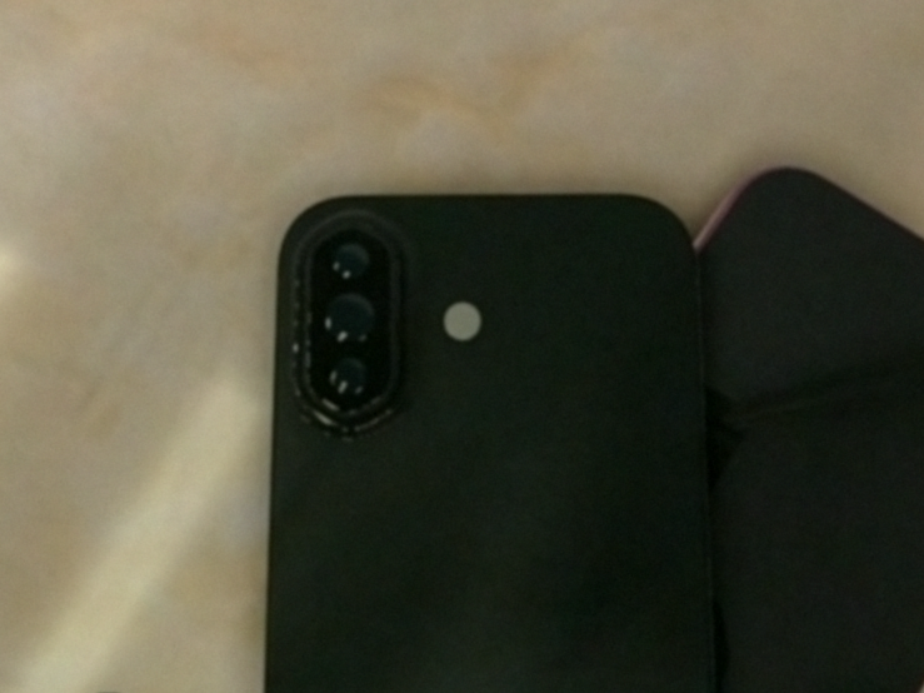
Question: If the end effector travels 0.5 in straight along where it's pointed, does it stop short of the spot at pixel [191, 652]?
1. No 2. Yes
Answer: 2. Yes

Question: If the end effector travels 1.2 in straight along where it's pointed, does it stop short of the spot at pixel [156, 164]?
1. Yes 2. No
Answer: 1. Yes

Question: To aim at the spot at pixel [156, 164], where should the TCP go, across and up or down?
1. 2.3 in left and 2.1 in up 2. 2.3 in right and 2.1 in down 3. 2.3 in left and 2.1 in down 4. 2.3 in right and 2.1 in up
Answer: 1. 2.3 in left and 2.1 in up

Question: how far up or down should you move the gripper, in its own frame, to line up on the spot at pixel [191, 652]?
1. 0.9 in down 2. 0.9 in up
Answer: 1. 0.9 in down

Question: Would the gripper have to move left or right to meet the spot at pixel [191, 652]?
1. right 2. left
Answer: 2. left

